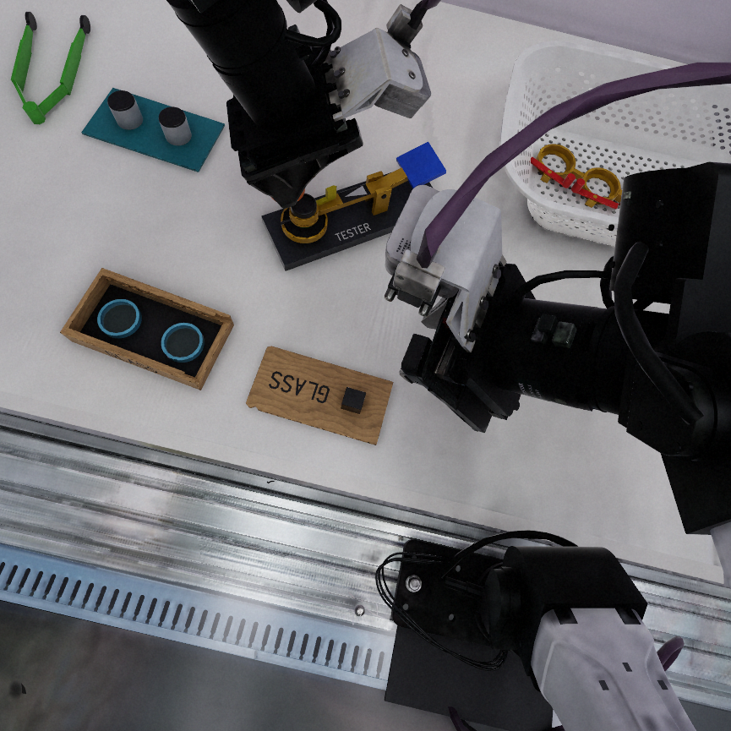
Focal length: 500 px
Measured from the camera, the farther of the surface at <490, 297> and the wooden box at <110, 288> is the wooden box at <110, 288>.
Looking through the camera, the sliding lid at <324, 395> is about fifty centimetres away.
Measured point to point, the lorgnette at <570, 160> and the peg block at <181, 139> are forty-eight centimetres apart.
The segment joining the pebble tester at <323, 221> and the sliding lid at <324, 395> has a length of nineteen centimetres.
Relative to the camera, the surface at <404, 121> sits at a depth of sixty-three centimetres.
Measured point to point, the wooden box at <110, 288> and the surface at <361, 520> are thirty-five centimetres apart.
